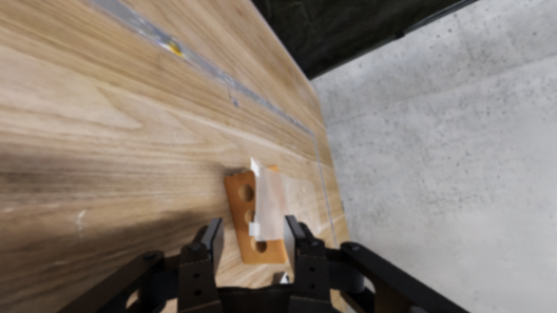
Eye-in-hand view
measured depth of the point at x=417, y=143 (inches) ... 31
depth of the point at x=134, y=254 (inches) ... 6
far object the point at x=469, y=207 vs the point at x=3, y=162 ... point at x=469, y=207
